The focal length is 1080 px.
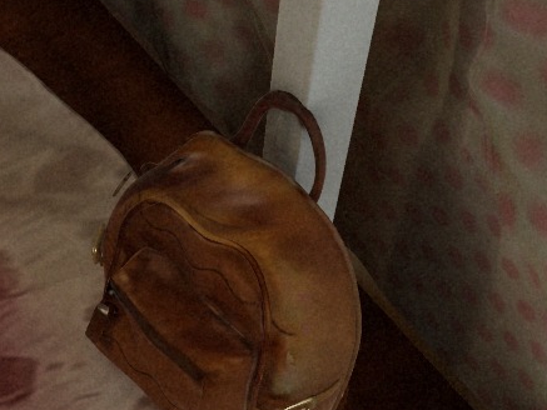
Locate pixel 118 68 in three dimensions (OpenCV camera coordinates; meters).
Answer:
(-0.209, -0.184, 1.466)

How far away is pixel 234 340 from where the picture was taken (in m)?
0.736

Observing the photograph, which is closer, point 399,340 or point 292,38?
point 292,38

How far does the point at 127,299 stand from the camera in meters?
0.767

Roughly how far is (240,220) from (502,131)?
0.605 ft

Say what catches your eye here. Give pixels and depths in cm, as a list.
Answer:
- brown backpack [258, 256]: 70.8 cm

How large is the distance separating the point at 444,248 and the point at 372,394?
382 mm

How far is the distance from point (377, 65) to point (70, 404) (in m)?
0.351

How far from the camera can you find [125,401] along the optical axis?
84.1 cm

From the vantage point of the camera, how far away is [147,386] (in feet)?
2.610

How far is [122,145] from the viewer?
1.387 m

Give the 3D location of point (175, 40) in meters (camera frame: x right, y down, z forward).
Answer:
(-0.098, -0.165, 1.096)

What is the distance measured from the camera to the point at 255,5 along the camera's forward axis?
0.914 meters

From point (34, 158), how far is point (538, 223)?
18.46 inches

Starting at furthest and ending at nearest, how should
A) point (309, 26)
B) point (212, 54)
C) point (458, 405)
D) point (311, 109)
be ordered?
1. point (458, 405)
2. point (212, 54)
3. point (311, 109)
4. point (309, 26)

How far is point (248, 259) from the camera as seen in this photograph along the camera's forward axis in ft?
2.319

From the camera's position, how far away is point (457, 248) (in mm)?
847

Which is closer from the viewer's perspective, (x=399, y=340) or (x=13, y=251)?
(x=13, y=251)
